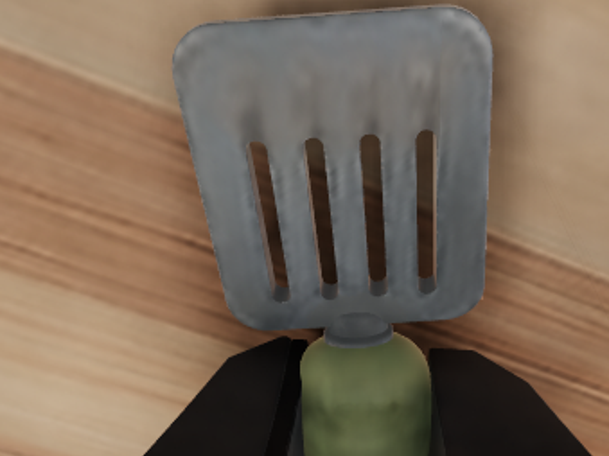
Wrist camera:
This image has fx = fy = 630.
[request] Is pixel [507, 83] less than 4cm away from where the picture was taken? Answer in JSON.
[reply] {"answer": false}
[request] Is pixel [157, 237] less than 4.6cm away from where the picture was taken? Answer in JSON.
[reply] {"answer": false}
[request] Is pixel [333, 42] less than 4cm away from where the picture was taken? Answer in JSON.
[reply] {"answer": false}
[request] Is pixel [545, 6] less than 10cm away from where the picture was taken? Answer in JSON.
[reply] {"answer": true}
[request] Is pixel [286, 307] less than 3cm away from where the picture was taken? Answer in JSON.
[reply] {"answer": false}
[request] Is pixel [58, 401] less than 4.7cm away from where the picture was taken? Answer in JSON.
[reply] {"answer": false}
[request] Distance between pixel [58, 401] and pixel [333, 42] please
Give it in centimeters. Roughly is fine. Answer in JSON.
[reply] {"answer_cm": 7}
